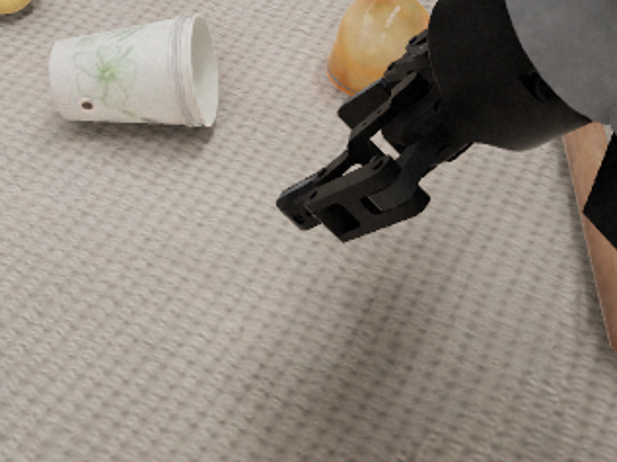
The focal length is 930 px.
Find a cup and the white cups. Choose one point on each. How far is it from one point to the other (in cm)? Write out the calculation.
Cup: pixel (203, 59), depth ≈ 62.8 cm
White cups: pixel (141, 84), depth ≈ 57.2 cm
Difference in the image plane ≈ 3.9 cm
Depth difference = 62.8 - 57.2 = 5.6 cm
Distance = √(difference in the image plane² + depth difference²) = √(3.9² + 5.6²) = 6.8 cm
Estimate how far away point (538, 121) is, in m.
0.352
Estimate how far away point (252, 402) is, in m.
0.476
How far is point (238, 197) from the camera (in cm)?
57.3
